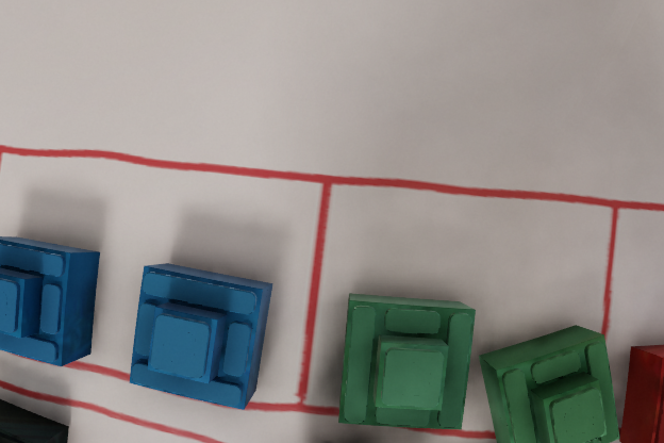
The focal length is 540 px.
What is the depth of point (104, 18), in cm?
15.4
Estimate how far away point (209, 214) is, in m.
0.152
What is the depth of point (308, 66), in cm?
15.4
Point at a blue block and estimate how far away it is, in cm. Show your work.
Position in the image: (219, 360)
Opposite edges: (186, 397), (210, 271)
Size in pixels = √((210 − 186)² + (397 − 271)²) = 128 px
Real size ≈ 3.4 cm
Distance from the camera = focal length × real size ÷ size in pixels = 540 × 3.4 ÷ 128 = 14.3 cm
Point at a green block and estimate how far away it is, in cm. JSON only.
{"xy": [527, 387], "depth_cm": 13.1}
